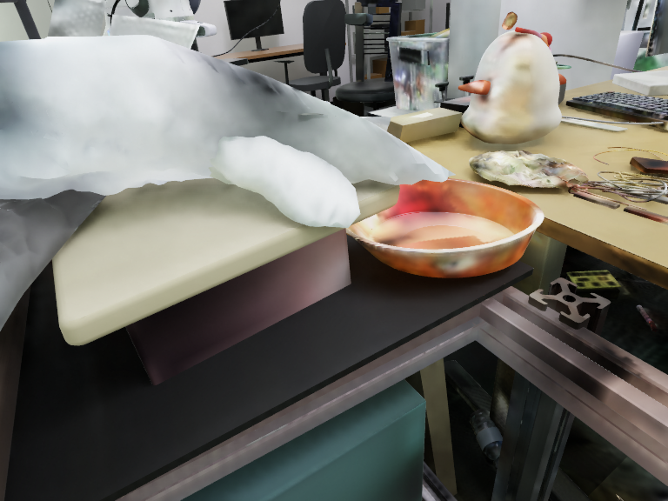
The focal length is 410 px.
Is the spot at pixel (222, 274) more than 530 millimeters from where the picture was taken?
No

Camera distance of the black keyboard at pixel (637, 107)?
899 millimeters

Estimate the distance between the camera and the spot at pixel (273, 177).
280 millimeters

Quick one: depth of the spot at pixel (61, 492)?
225 millimeters

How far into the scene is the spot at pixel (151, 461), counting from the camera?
236 millimeters

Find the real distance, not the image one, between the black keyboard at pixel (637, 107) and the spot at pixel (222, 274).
1037 millimeters

